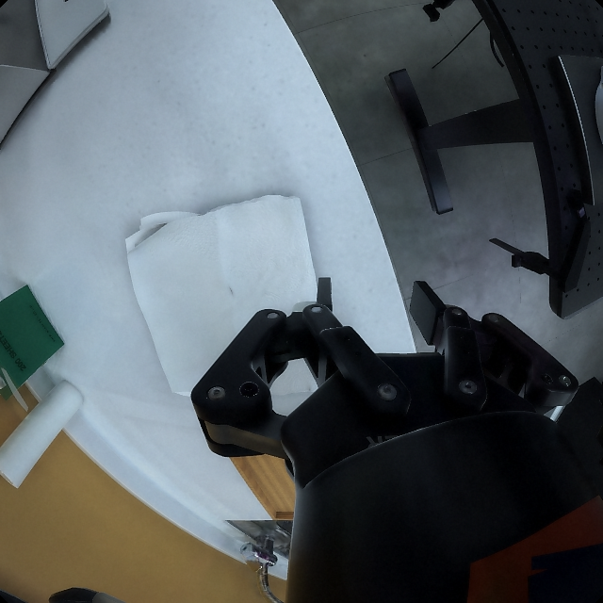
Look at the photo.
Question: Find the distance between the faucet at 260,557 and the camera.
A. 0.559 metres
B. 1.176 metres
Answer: A

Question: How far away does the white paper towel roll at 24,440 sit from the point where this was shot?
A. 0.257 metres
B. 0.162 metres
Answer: A

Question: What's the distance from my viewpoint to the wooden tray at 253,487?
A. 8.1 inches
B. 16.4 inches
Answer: B

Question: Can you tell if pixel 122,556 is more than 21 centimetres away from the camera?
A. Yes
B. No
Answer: A

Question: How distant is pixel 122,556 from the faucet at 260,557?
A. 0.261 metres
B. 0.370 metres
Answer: B

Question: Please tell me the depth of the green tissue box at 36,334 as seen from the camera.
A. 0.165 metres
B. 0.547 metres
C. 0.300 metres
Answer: C

